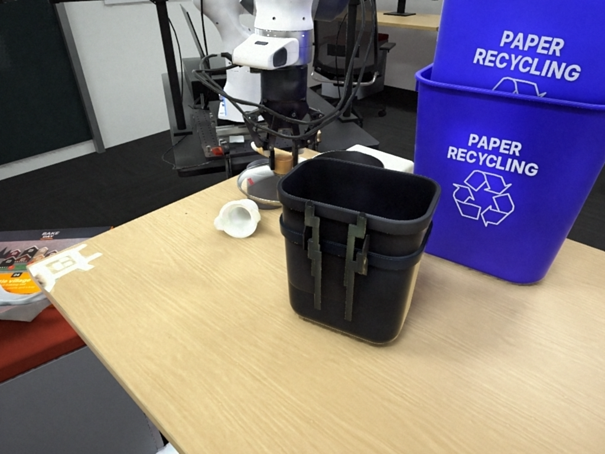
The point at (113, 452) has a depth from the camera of 106 cm.
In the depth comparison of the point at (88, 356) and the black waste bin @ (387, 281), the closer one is the black waste bin @ (387, 281).
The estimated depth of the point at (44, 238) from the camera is 105 cm.
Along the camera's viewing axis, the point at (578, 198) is 57 cm out.
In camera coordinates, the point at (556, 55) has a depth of 50 cm.
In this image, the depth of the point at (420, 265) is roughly 73 cm.
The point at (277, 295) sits 66 cm from the camera.
